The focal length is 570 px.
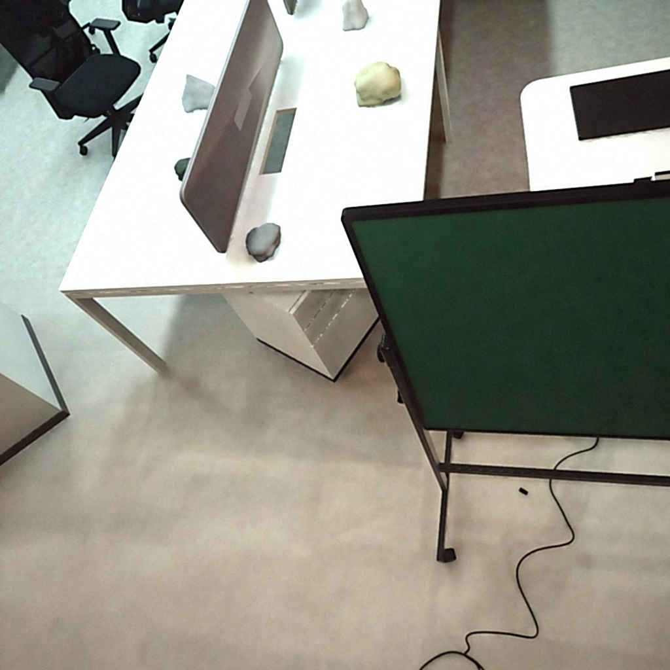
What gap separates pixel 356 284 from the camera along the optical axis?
75.15 inches

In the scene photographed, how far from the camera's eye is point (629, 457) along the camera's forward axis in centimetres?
207.6

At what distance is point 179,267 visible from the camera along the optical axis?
2117 mm

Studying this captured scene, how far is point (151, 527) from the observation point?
2.444 m

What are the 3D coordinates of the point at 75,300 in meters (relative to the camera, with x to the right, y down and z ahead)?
(-1.031, -0.137, 2.284)

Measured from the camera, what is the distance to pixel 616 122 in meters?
1.894

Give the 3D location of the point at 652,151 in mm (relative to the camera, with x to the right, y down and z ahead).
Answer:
(1007, -583, 1825)

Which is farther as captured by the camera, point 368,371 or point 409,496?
point 368,371

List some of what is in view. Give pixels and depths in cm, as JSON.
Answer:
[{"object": "black cable", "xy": [473, 660], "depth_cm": 188.8}]

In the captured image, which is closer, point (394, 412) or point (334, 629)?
point (334, 629)

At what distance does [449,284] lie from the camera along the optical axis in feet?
3.365

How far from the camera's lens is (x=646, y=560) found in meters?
1.905

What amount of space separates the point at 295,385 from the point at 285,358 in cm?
15.8

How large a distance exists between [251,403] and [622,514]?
154.2 cm

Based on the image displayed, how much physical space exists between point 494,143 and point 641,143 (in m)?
1.222

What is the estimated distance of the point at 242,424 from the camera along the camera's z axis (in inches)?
101.31

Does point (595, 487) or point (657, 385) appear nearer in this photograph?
point (657, 385)

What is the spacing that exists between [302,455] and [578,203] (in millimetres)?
1819
